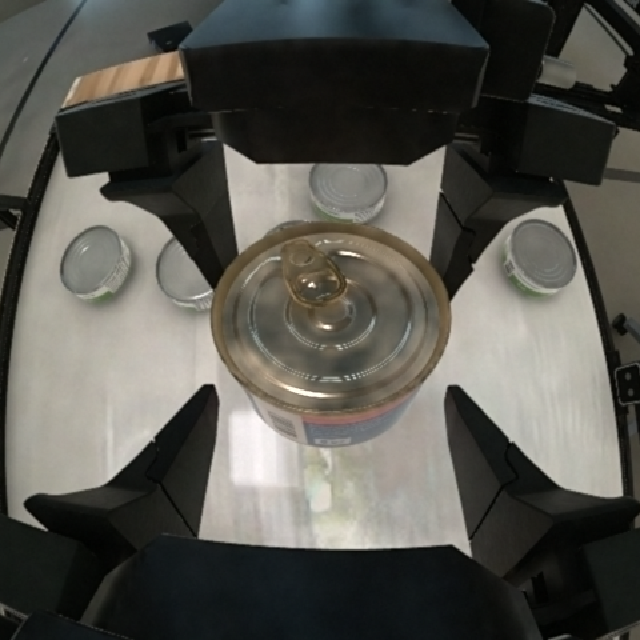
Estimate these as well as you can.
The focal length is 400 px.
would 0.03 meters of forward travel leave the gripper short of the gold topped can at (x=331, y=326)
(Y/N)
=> N
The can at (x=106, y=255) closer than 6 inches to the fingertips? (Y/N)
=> N
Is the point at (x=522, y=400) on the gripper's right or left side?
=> Right, that's it.
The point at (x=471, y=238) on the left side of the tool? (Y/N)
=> N
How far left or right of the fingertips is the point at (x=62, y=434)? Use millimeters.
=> Just about 305 millimeters to the left.
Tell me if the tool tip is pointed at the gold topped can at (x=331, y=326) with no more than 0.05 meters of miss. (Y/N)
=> Y
